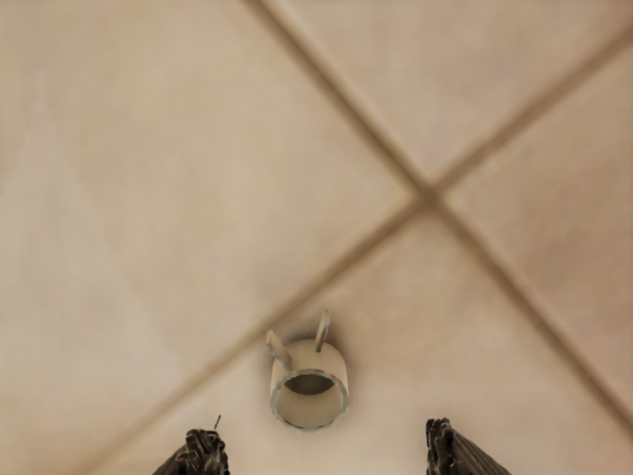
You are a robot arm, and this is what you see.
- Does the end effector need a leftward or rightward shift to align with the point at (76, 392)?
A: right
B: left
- B
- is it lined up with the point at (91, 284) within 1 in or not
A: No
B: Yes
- A
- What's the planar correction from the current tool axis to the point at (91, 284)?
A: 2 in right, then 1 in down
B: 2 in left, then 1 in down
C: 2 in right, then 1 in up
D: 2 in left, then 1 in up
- D
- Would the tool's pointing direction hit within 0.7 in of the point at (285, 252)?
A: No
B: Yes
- A
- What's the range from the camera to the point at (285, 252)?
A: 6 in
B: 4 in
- B
